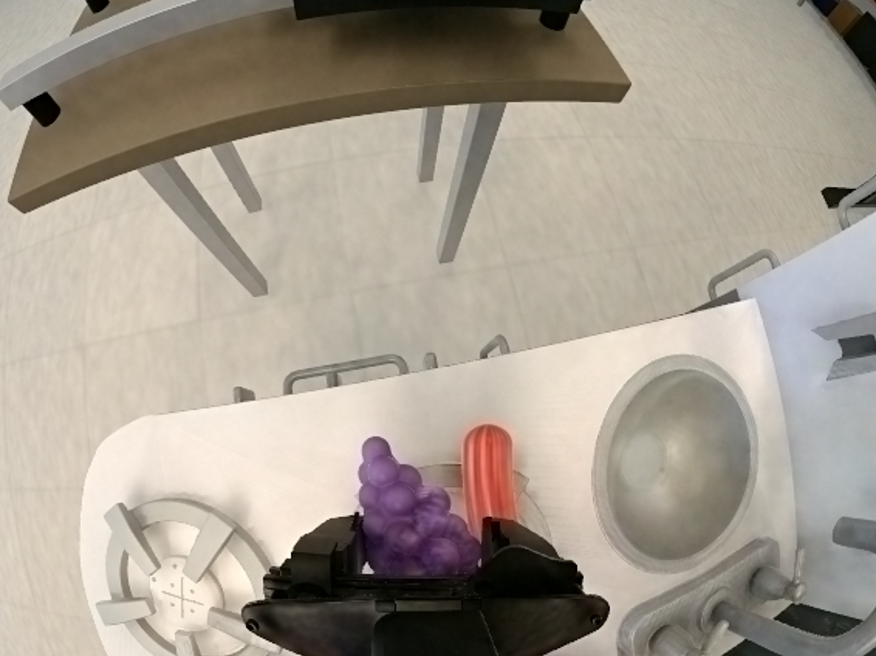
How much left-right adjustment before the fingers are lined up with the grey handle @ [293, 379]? Left 4.6 in
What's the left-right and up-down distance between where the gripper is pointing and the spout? Right 8.3 in, then down 4.2 in
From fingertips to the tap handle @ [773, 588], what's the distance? 11.0 in
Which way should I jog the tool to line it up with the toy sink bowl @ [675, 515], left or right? Right
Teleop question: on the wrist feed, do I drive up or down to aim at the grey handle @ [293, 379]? Up
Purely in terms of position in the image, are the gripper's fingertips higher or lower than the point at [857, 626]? Higher
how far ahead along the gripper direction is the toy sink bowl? 5.0 in
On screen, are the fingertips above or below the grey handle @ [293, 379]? Below
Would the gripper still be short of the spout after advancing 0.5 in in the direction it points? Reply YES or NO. YES
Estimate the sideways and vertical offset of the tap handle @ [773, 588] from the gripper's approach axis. Right 10.1 in, then down 4.0 in
